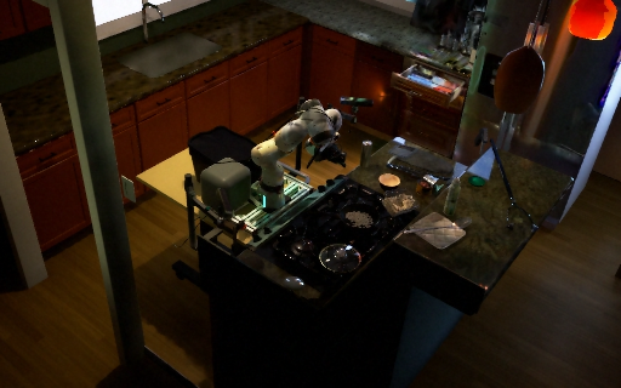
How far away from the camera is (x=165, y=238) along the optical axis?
4380 mm

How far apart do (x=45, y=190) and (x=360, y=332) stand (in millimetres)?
2164

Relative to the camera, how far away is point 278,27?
5.094 meters

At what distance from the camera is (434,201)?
3.100 meters

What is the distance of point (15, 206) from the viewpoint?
3594 millimetres

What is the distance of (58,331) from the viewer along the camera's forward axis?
12.105ft

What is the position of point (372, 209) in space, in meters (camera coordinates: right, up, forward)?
(0.312, -0.076, 3.151)

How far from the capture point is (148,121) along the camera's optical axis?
4303 millimetres

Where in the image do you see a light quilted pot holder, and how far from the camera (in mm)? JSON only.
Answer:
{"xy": [442, 235], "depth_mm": 2881}

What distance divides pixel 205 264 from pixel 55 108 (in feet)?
6.067

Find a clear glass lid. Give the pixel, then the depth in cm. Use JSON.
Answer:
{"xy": [337, 254], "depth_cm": 286.1}

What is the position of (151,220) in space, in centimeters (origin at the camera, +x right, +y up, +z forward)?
(-114.2, -18.7, 452.2)

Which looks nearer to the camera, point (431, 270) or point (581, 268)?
point (431, 270)

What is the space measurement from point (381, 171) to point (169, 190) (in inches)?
46.82

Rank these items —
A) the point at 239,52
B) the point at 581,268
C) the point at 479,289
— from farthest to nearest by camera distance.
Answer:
the point at 239,52, the point at 581,268, the point at 479,289

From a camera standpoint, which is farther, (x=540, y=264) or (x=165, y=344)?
(x=540, y=264)

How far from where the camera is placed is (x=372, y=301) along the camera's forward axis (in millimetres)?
2788

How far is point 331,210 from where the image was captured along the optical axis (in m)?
3.259

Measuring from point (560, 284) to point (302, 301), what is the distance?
254.6 cm
